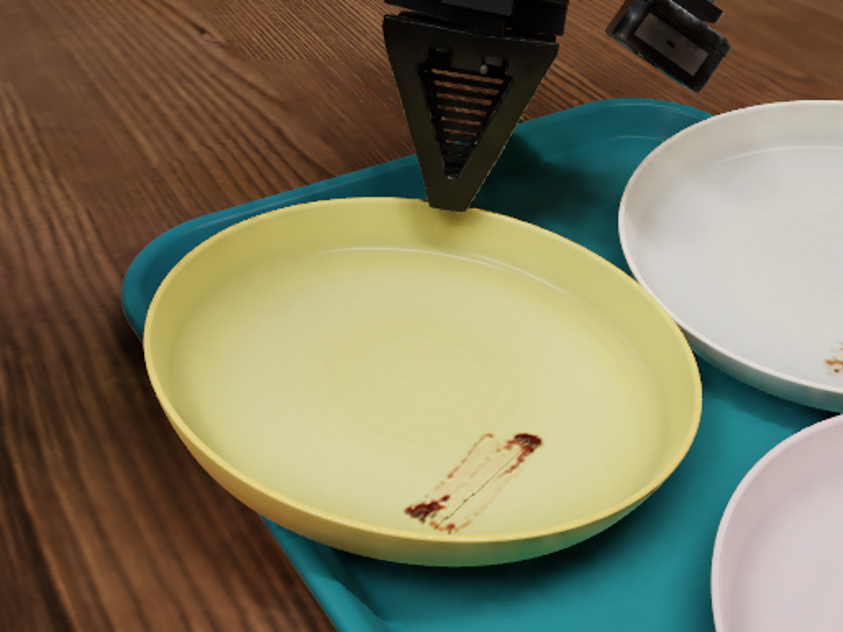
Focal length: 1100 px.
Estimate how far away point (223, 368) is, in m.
0.368
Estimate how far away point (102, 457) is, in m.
0.360
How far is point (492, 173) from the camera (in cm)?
51.5
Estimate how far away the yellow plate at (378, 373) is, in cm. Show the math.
Physical span ≈ 18.3 cm
Edge pixels: (144, 339), (698, 426)
Apparent span = √((698 − 144)² + (426 − 339)²) = 561 px
Depth = focal length × physical span ÷ apparent span = 1100 × 18.3 ÷ 561 = 35.9 cm
